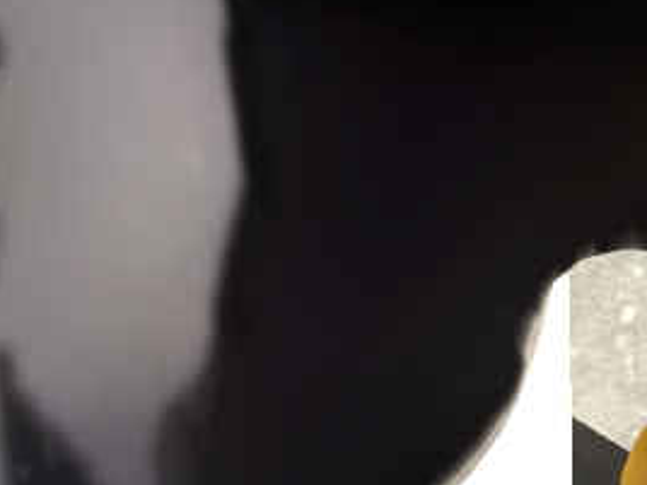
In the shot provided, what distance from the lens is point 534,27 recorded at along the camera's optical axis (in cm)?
22.7

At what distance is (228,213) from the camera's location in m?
0.217

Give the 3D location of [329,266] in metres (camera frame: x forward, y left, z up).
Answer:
(0.225, -0.001, -0.007)

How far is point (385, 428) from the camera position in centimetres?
22.6

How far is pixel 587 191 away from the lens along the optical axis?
230mm

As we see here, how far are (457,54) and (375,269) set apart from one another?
60 mm

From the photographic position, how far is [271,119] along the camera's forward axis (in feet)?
0.730

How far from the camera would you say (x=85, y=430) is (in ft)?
0.732

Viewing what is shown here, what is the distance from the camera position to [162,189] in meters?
0.213

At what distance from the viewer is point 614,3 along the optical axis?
0.230 metres

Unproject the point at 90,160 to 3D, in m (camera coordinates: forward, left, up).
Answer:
(0.214, 0.060, 0.021)

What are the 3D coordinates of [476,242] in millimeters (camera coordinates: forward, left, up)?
(228, -41, 0)

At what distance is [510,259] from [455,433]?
0.050 metres

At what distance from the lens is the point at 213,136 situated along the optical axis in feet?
0.699
